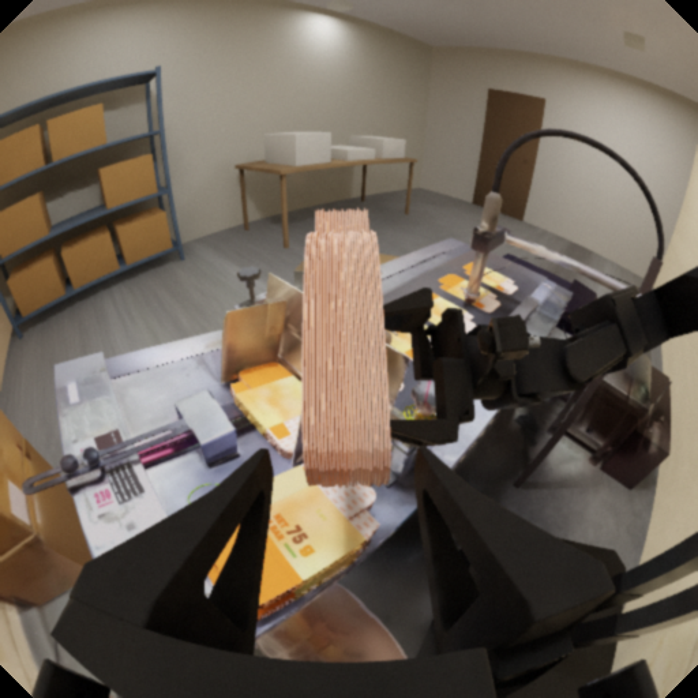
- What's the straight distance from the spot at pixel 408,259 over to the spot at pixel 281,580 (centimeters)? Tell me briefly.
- roughly 98cm
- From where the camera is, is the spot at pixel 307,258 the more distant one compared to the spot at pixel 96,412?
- nope
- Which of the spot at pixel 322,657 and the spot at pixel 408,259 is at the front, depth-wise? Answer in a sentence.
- That would be the spot at pixel 322,657.
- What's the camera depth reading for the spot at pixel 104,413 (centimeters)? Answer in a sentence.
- The camera is 38cm from the spot at pixel 104,413.
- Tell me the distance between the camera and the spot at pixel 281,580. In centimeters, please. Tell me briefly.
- 24cm.
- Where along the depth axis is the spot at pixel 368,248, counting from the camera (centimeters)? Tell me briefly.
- Depth: 10cm.
